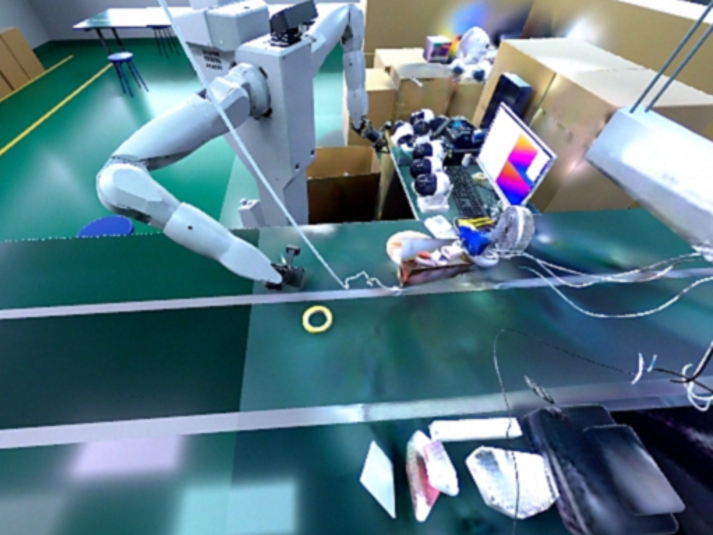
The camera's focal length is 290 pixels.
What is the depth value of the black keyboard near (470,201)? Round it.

The range from the camera to the black keyboard near (470,201) is 152 centimeters.

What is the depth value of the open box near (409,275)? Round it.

The range from the camera to the open box near (409,275) is 109 centimeters.

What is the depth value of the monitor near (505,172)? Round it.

The range from the camera to the monitor near (505,172) is 141 centimeters.

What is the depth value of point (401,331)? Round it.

The range from the camera to point (401,331) is 105 centimeters.

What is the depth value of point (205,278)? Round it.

The range from the camera to point (205,278) is 112 centimeters.

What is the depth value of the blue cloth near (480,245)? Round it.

The range from the camera to the blue cloth near (480,245) is 120 centimeters.

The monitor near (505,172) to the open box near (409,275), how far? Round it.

The distance of the monitor near (505,172) from the open box near (409,275) is about 74 centimeters.

